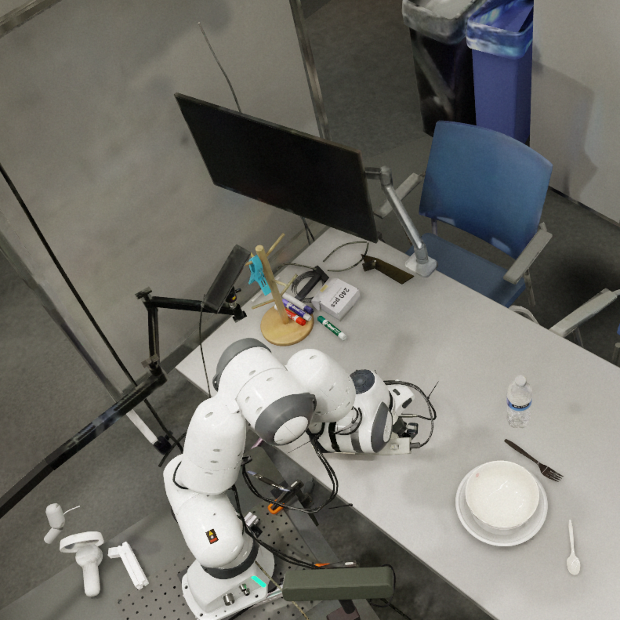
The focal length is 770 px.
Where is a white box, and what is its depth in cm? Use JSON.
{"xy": [342, 299], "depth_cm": 237.5}
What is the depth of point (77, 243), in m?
2.569
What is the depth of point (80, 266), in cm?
262.5
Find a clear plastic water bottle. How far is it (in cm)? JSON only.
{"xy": [520, 417], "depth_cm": 200.8}
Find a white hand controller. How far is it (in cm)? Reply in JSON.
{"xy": [87, 547], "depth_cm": 193.6}
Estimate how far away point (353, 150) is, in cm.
203.5
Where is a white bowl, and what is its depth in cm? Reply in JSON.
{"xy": [505, 482], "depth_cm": 195.4}
